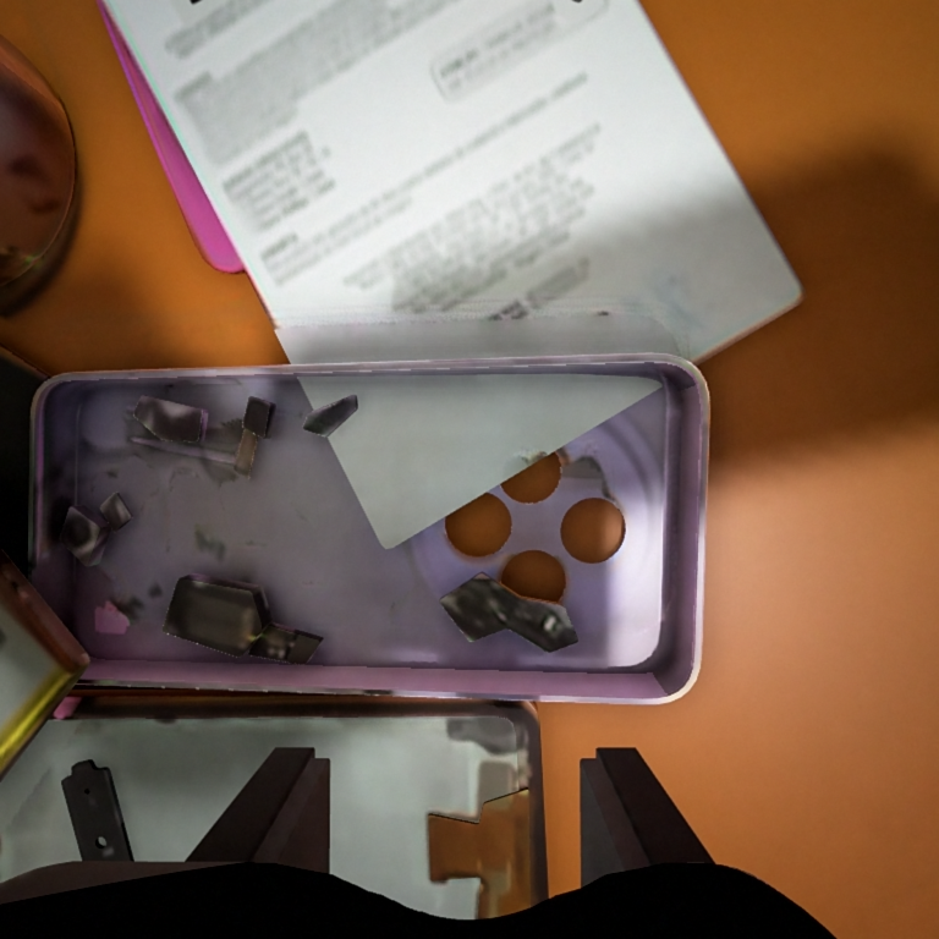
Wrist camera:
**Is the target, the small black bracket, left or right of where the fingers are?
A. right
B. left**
B. left

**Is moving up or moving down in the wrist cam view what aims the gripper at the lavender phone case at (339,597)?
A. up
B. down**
A. up

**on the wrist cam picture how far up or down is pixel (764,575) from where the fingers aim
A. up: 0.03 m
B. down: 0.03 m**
A. up: 0.03 m

